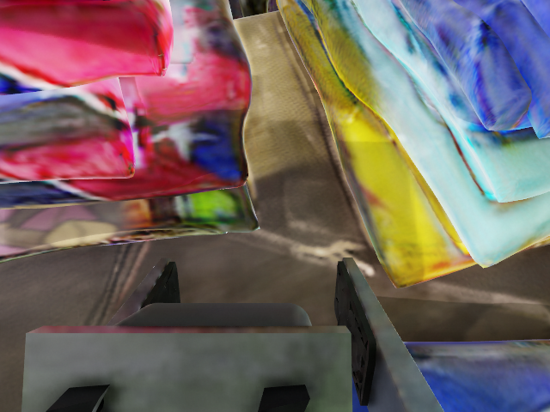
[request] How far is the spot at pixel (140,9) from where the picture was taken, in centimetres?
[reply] 6.3
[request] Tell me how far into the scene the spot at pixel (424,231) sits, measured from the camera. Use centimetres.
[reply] 14.4
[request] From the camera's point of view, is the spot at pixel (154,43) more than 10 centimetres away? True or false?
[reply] False
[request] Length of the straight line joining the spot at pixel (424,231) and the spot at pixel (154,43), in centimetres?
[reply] 13.1
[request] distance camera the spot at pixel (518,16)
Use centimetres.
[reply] 9.8
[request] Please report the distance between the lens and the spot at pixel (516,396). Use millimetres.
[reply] 117
